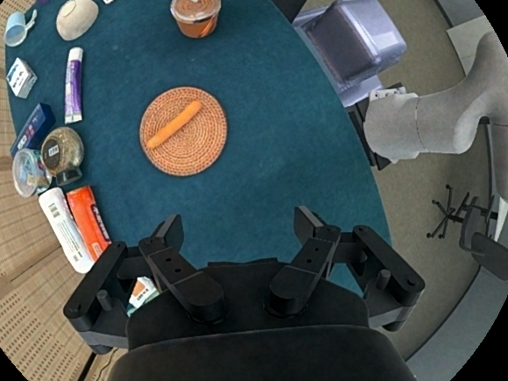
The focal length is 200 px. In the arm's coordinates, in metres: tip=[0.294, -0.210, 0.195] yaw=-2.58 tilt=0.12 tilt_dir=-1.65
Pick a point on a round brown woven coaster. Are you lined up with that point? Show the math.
Round brown woven coaster: pixel (180, 149)
Where the gripper would land: (225, 180)
Error right in the picture ~ -0.076 m
Error up in the picture ~ 0.063 m
Picture right, in the arm's axes = (cos(yaw), sin(yaw)) = (cos(-2.58), sin(-2.58)) = (-0.846, -0.533)
Picture up, in the arm's axes = (-sin(yaw), cos(yaw)) = (0.533, -0.846)
Move = error right * picture right + error up * picture up = -0.076 * (-0.846, -0.533) + 0.063 * (0.533, -0.846) = (0.098, -0.013) m
Goal = tip + move = (0.294, -0.210) + (0.098, -0.013) = (0.392, -0.223) m
Distance to move = sqrt(0.098**2 + (-0.013)**2) = 0.099 m
Lined up (within 0.02 m)? 0.099 >= 0.02, so no
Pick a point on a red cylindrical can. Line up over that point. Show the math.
Red cylindrical can: pixel (94, 232)
Where the gripper would land: (225, 180)
Error right in the picture ~ -0.260 m
Error up in the picture ~ -0.076 m
Picture right, in the arm's axes = (cos(yaw), sin(yaw)) = (cos(-2.58), sin(-2.58)) = (-0.846, -0.533)
Picture up, in the arm's axes = (-sin(yaw), cos(yaw)) = (0.533, -0.846)
Move = error right * picture right + error up * picture up = -0.260 * (-0.846, -0.533) + (-0.076) * (0.533, -0.846) = (0.179, 0.203) m
Goal = tip + move = (0.294, -0.210) + (0.179, 0.203) = (0.473, -0.007) m
Distance to move = sqrt(0.179**2 + 0.203**2) = 0.271 m
Already lined up (within 0.02 m)? 0.271 >= 0.02, so no
